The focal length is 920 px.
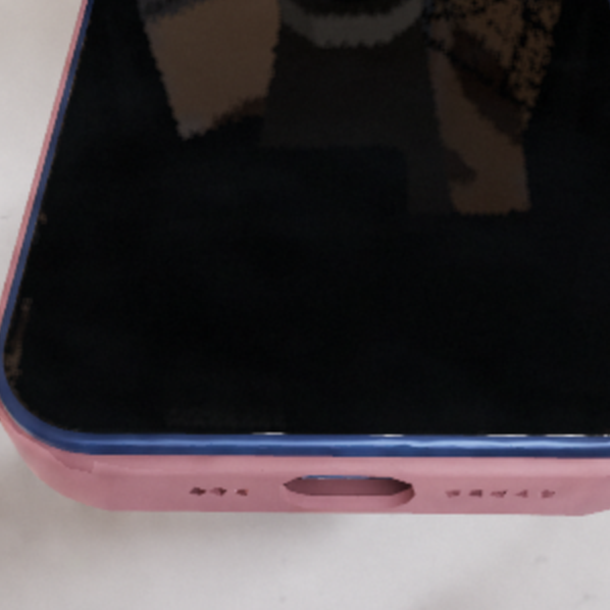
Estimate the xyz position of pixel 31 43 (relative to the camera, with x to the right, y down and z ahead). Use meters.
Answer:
(-0.072, -0.069, 0.250)

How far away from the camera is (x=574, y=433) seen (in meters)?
0.084

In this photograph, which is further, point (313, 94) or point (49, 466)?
point (313, 94)

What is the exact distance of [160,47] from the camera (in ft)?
0.398

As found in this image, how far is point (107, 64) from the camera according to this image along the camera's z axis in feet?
0.393

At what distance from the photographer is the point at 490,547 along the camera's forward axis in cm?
16.5

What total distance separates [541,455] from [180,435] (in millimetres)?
34

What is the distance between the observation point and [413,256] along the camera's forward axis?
98 millimetres

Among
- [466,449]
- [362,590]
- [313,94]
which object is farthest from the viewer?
[362,590]

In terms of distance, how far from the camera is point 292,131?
11.1 centimetres

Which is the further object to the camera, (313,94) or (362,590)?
(362,590)

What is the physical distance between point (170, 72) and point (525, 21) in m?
0.046

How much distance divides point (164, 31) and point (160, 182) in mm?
28

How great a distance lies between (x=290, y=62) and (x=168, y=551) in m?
0.092

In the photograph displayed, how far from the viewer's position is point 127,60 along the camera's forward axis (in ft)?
0.394

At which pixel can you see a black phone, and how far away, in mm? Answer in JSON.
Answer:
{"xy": [462, 151], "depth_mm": 108}

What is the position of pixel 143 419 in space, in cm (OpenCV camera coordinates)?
(-1.5, 1.1, 8.7)

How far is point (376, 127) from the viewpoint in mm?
111
